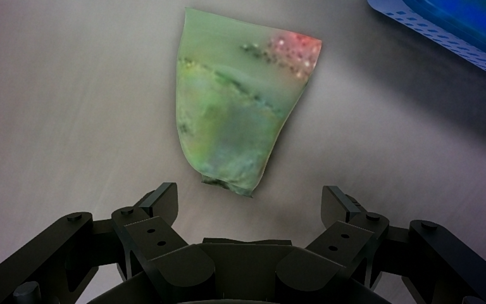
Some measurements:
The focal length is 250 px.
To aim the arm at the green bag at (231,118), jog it 0.013 meters to the left and 0.044 meters up.
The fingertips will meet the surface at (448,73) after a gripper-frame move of 0.152 meters to the right, 0.077 meters up and 0.061 meters forward.
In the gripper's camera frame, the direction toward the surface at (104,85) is up.
